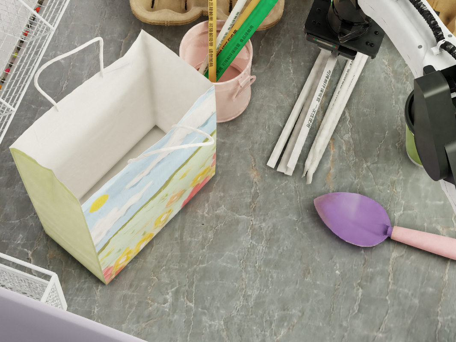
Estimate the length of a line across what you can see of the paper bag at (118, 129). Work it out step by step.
Physical size ≈ 26.1 cm
Opposite edges: (37, 213), (185, 61)
Size in pixels = sqrt((185 - 37)^2 + (213 - 61)^2) = 212 px
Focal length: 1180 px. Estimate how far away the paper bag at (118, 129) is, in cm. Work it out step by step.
Depth = focal length * physical size / size in pixels = 1180 * 26.1 / 212 = 145.3 cm
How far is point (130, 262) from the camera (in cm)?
152.7
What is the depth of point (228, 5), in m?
1.650
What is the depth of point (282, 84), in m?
1.633
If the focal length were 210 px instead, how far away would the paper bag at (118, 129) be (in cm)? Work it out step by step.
Depth = focal length * physical size / size in pixels = 210 * 26.1 / 212 = 25.9 cm
